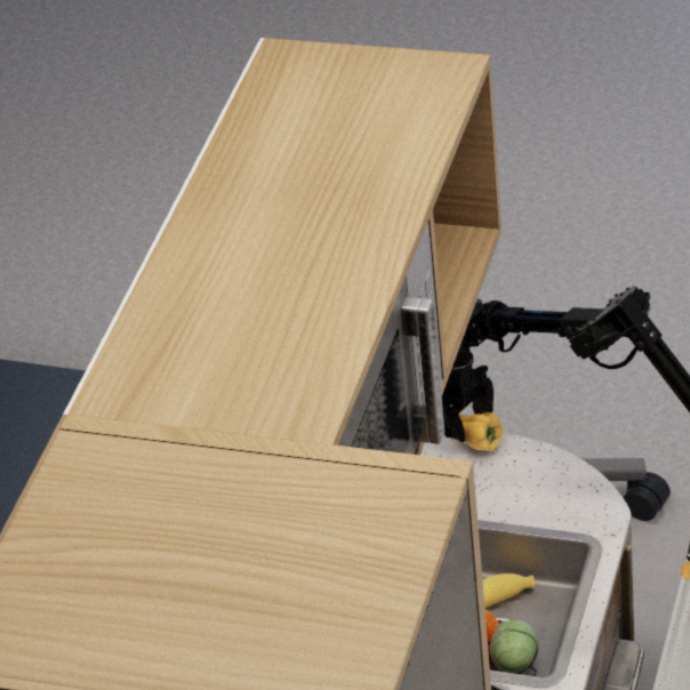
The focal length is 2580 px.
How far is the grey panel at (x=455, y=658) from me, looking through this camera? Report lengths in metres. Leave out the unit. 2.31
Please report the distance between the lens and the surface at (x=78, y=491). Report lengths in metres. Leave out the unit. 2.31
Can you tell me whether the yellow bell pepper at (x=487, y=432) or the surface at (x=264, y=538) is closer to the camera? surface at (x=264, y=538)
